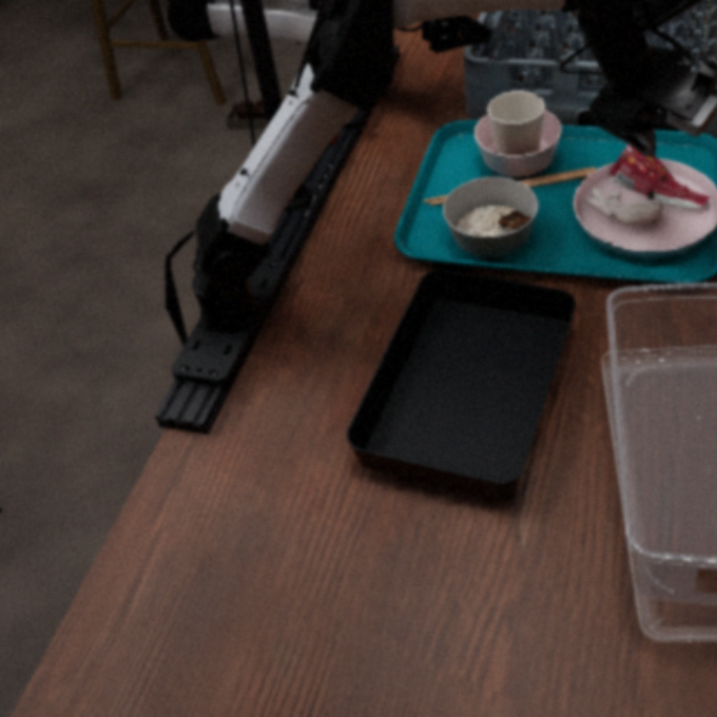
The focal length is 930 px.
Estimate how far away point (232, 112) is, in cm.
281.9
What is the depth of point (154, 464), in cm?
100.2
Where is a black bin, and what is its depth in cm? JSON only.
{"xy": [430, 384], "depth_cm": 103.6}
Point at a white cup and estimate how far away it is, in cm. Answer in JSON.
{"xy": [510, 133], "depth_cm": 123.0}
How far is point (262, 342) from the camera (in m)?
1.11
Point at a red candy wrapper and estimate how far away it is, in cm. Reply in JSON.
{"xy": [660, 184], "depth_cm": 119.2}
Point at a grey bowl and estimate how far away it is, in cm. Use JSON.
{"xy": [491, 248], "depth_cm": 114.1}
